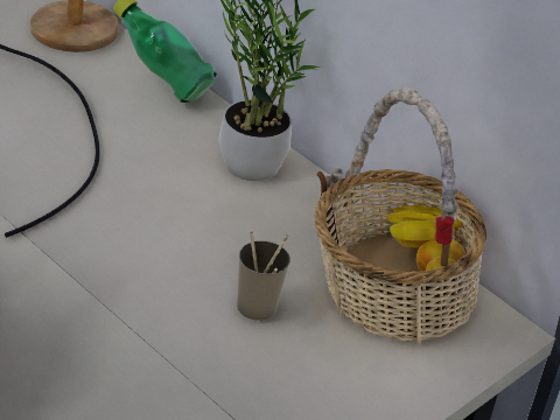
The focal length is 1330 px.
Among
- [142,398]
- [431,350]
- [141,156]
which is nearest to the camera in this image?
[142,398]

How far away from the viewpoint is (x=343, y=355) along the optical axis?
138.0cm

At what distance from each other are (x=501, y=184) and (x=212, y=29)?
1.556 ft

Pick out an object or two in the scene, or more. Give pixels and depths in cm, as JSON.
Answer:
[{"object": "wicker basket", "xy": [362, 293], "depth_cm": 137.0}, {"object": "wooden mug tree stand", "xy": [60, 29], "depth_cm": 179.9}, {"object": "yellow bananas", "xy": [417, 219], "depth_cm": 144.6}, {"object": "green bottle", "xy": [183, 79], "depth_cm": 167.0}, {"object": "green potted plant", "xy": [249, 140], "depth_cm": 155.4}]

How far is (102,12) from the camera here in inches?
72.72

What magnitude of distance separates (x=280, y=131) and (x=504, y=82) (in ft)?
1.015

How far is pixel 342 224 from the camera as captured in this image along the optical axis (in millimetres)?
1455

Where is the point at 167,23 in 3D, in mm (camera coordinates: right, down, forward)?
(-143, -236, 1691)

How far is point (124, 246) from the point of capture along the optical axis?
1.476 metres

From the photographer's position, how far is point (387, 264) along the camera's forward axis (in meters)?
1.463

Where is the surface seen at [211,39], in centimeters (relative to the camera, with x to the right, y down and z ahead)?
(-8.8, -22.0, 171.2)

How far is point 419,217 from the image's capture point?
1446mm

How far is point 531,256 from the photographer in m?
1.421

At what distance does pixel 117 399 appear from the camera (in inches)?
50.97

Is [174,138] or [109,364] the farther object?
[174,138]

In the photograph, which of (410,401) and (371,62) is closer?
(410,401)

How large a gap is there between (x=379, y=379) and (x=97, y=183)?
1.399ft

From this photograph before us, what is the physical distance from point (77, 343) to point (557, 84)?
0.543 meters
